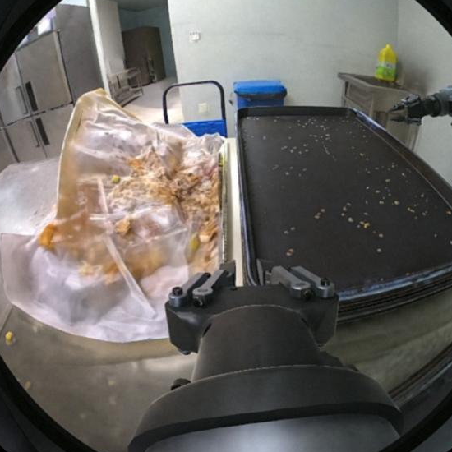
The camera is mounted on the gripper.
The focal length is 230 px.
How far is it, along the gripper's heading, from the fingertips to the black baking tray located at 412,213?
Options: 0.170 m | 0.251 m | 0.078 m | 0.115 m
0.078 m
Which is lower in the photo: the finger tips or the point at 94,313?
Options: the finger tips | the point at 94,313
the point at 94,313
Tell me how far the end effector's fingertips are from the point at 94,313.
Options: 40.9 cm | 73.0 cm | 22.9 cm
22.9 cm
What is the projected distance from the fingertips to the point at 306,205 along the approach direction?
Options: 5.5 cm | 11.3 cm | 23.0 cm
11.3 cm
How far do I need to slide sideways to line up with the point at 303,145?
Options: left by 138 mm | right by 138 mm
right by 138 mm
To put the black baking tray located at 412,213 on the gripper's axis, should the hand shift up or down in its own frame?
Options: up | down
up
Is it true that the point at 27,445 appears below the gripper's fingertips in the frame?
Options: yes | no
yes
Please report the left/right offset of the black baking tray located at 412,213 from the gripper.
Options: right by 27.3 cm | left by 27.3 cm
right by 27.3 cm
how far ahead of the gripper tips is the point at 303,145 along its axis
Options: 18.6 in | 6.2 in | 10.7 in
10.7 in
